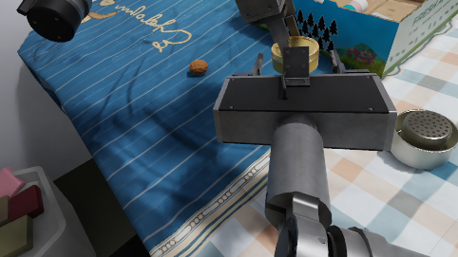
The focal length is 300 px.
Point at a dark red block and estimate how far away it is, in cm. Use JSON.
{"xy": [28, 196], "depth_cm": 109.2}
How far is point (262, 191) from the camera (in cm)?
44.1
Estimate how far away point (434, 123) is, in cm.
39.4
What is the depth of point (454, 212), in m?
0.36
